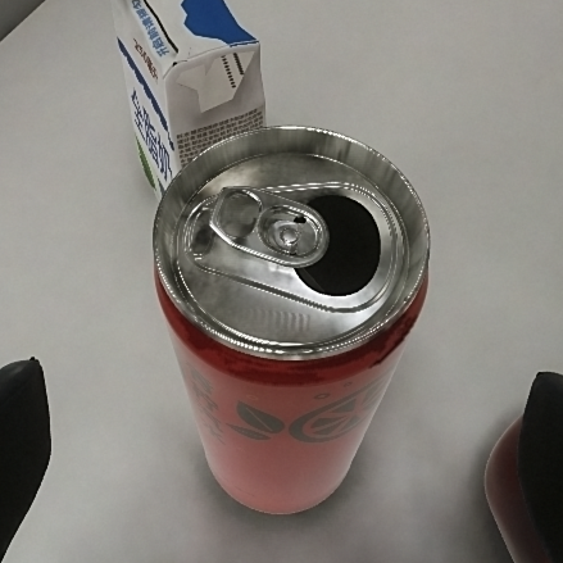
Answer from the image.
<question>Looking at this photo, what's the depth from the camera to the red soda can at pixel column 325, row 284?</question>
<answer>18.9 cm</answer>
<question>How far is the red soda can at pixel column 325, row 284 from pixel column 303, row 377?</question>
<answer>7.4 cm</answer>
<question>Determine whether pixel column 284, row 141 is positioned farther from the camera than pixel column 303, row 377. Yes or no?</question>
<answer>Yes</answer>
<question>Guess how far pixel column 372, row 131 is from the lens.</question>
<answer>33.2 cm</answer>
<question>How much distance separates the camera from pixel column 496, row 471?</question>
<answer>21.5 cm</answer>
